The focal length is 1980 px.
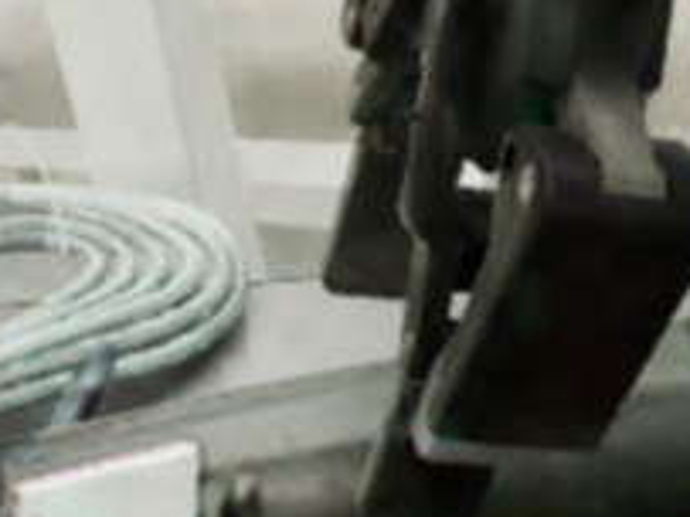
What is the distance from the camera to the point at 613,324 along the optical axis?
0.978 feet

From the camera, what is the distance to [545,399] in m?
0.31

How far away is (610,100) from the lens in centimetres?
29.7

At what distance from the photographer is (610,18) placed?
302 millimetres

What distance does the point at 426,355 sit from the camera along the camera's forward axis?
33.2 cm

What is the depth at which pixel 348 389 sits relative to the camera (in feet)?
1.31

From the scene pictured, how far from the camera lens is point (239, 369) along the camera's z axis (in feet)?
1.55

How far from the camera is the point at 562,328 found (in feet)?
0.98

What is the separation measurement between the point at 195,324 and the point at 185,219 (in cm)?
3.6

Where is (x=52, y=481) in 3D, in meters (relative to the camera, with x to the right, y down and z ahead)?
(-0.059, 0.045, 0.396)

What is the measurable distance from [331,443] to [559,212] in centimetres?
12.3

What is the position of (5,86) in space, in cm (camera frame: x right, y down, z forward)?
(-33.4, -17.0, 193.8)
